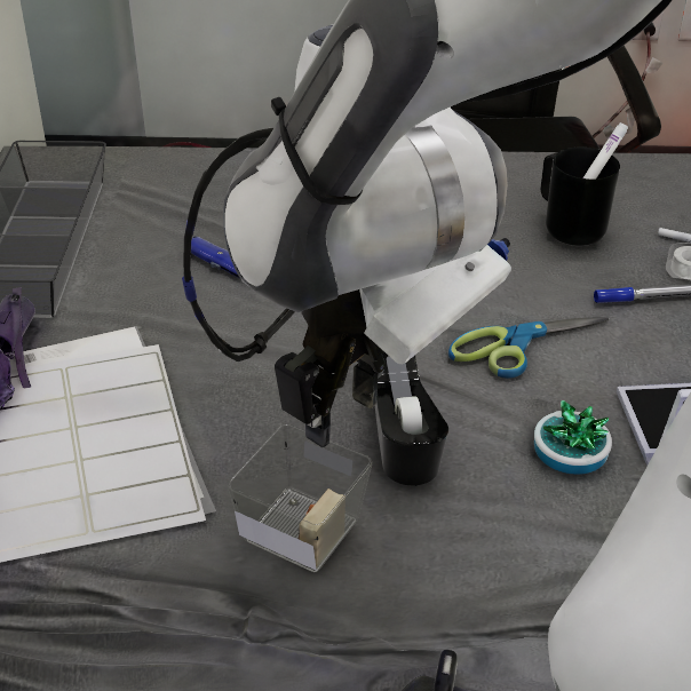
what's the gap in depth from the clear box at column 284, row 470 to the small white tape roll at column 685, row 267
30 centimetres
please estimate depth for the clear compartment tray at column 22, row 236
137 centimetres
i need the depth for the black cup at column 582, row 200
139 centimetres
